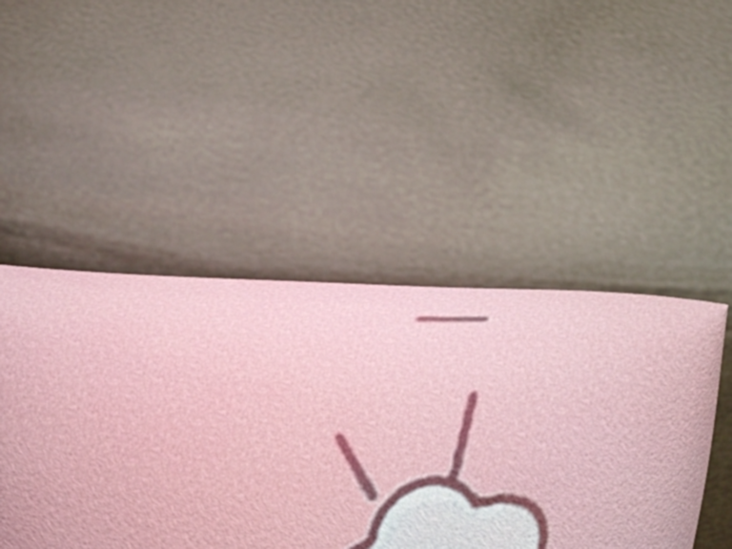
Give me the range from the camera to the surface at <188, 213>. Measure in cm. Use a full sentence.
Looking through the camera, the surface at <188, 213> is about 91.9 cm away.

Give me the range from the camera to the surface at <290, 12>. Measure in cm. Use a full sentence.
Looking through the camera, the surface at <290, 12> is about 95.6 cm away.

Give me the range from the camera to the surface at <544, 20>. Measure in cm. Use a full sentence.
Looking through the camera, the surface at <544, 20> is about 97.3 cm away.

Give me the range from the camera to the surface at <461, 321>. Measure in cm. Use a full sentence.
Looking through the camera, the surface at <461, 321> is about 87.8 cm away.

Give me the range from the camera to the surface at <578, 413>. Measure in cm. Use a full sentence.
Looking through the camera, the surface at <578, 413> is about 85.9 cm away.

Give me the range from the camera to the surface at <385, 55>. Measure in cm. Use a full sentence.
Looking through the camera, the surface at <385, 55> is about 95.0 cm away.

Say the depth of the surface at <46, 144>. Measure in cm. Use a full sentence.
In camera coordinates, the surface at <46, 144> has a depth of 92.2 cm.

